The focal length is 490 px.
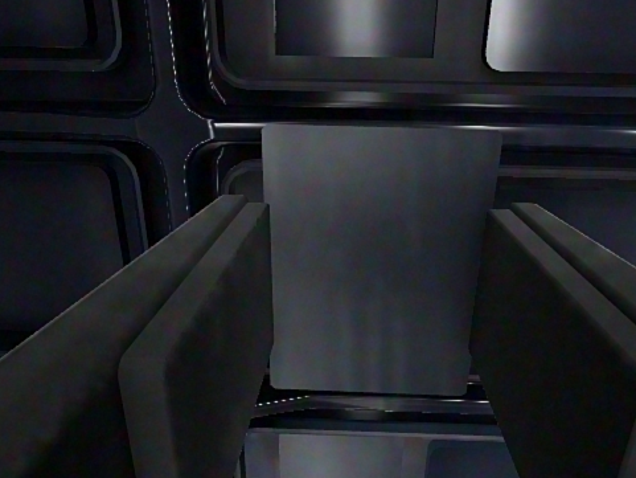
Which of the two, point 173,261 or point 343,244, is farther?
point 343,244

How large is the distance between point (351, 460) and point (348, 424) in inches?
0.43

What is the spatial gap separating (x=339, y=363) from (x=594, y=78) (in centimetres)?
7.1

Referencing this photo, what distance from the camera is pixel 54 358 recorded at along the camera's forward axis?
30 millimetres

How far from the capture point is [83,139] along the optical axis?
0.103 m

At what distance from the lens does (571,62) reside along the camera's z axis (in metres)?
0.093

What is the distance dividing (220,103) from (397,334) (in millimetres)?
58

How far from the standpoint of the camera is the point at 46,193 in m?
0.108

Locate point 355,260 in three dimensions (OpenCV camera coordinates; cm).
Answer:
(0.5, 0.3, 7.0)

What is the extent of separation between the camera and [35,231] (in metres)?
0.111

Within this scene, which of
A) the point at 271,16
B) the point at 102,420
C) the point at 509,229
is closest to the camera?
the point at 102,420

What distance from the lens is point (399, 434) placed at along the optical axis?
11.5 cm

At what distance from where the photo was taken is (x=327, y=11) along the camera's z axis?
9.3 centimetres

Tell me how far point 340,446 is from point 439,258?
0.073m

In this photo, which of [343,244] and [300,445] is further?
[300,445]

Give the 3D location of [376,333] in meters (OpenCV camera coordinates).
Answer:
(0.009, 0.014, 0.073)

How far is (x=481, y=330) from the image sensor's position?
0.215ft
